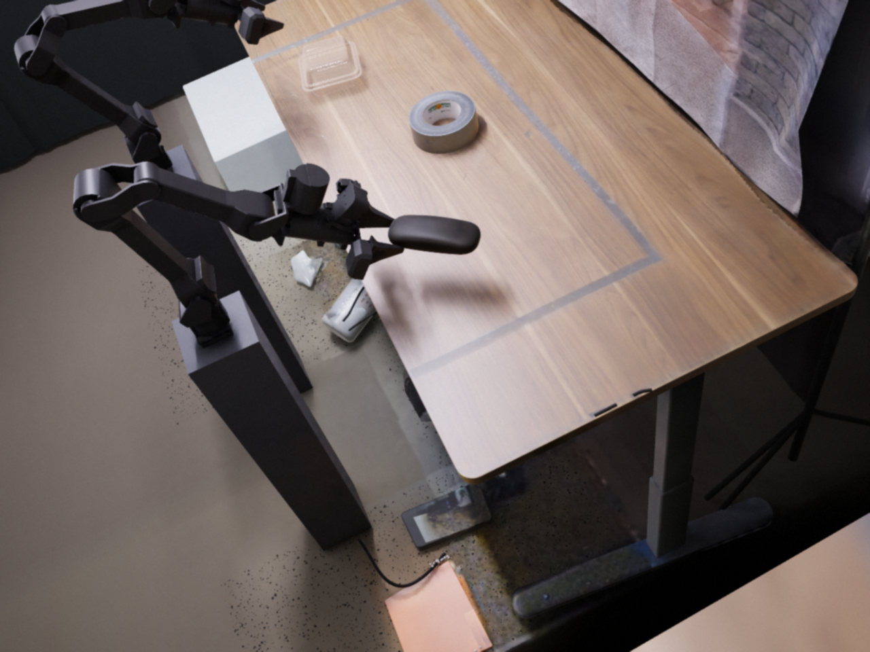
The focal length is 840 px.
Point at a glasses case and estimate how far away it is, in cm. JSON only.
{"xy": [433, 238], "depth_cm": 143.6}
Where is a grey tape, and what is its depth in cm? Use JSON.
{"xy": [451, 108], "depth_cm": 178.7}
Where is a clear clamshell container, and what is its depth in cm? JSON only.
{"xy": [335, 56], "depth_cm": 189.3}
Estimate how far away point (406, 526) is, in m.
2.190
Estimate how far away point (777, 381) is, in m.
2.272
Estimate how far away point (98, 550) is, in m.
2.345
